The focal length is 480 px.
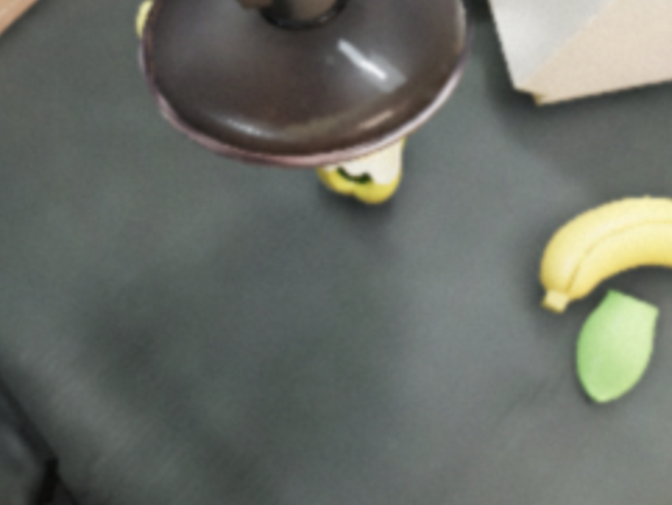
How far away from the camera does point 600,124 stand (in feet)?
0.94

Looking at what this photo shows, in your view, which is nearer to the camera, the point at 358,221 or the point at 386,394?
the point at 386,394

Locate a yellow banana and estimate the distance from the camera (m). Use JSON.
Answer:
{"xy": [653, 241], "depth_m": 0.228}

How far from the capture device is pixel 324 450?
0.806 feet

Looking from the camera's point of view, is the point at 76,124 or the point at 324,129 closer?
the point at 324,129

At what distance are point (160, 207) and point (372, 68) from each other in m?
0.20

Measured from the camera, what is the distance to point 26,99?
361 millimetres

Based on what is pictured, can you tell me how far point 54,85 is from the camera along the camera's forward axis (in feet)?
1.19

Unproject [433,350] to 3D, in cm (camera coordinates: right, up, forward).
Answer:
(5.3, -5.3, 25.5)

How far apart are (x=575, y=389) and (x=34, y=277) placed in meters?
0.32

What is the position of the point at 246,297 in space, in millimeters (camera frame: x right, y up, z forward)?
(-52, -27, 282)

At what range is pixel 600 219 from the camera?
234 mm

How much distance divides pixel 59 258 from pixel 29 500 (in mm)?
144

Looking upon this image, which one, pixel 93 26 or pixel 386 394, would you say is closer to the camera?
pixel 386 394

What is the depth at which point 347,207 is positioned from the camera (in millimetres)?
293

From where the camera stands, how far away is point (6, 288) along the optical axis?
30.7cm

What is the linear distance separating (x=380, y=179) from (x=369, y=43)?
0.11 m

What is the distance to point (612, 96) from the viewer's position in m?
0.29
